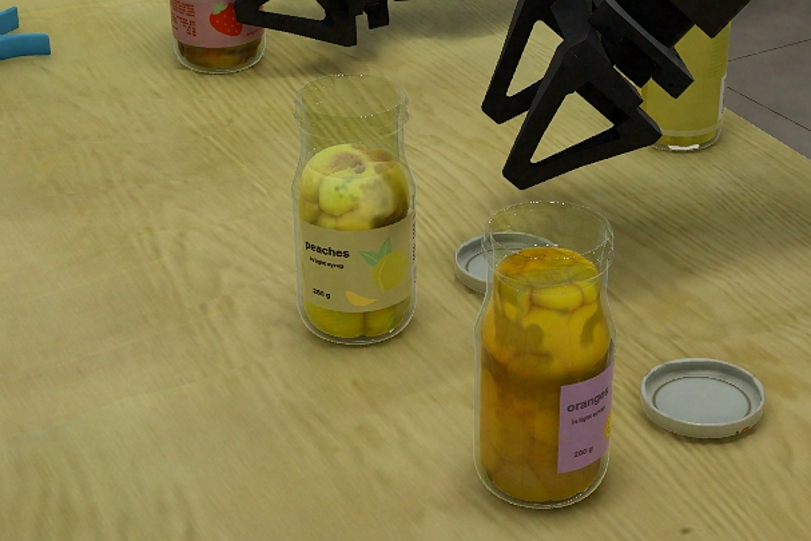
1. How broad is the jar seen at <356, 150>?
6.0 centimetres
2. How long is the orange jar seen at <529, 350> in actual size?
13.4 centimetres
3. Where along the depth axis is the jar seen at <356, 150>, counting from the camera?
85.2 centimetres
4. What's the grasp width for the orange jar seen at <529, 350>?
5.9 centimetres
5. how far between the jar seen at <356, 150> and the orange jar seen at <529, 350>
16.1 centimetres
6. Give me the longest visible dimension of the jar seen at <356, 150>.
13.4 centimetres
